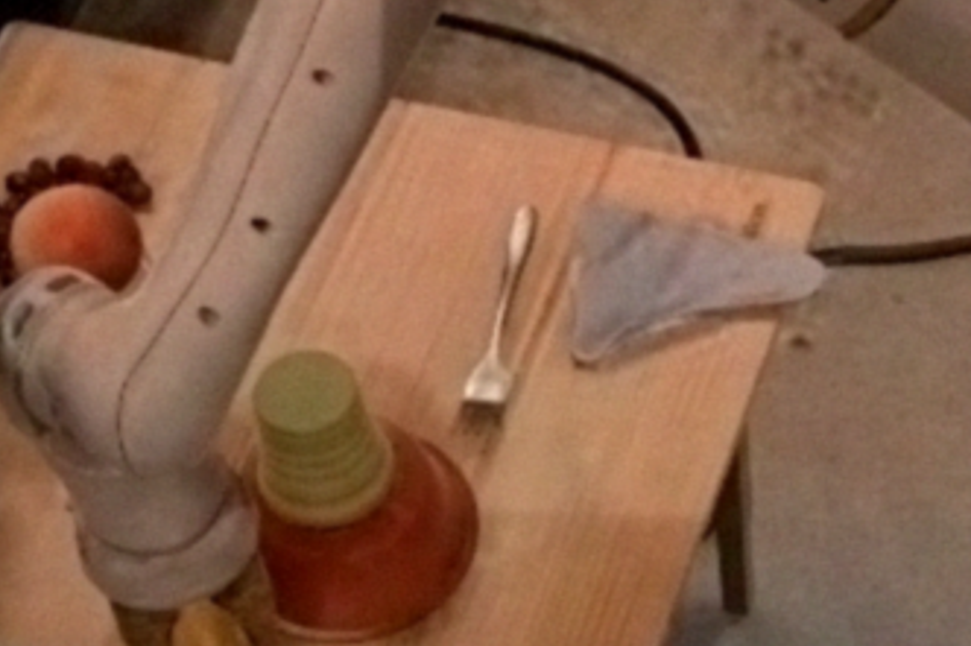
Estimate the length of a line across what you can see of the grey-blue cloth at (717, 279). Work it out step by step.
Actual size ≈ 16.7 cm
Edge pixels: (568, 279), (826, 279)
Apparent size = 826 − 568 = 258 px
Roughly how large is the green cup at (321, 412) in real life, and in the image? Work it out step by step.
Actual size ≈ 10.3 cm
Edge pixels: (317, 351), (330, 525)
Apparent size = √((330 − 317)² + (525 − 351)²) = 174 px
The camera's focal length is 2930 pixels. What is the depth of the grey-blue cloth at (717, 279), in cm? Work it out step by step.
Distance = focal length × actual size / apparent size = 2930 × 16.7 / 258 = 189.7 cm
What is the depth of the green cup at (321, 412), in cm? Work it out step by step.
Distance = focal length × actual size / apparent size = 2930 × 10.3 / 174 = 173.4 cm
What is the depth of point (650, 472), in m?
1.812
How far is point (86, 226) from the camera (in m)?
1.698
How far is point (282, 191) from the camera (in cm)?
146.4
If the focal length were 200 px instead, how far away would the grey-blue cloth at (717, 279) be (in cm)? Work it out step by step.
Distance = focal length × actual size / apparent size = 200 × 16.7 / 258 = 12.9 cm
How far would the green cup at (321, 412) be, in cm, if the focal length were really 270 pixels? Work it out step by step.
Distance = focal length × actual size / apparent size = 270 × 10.3 / 174 = 16.0 cm
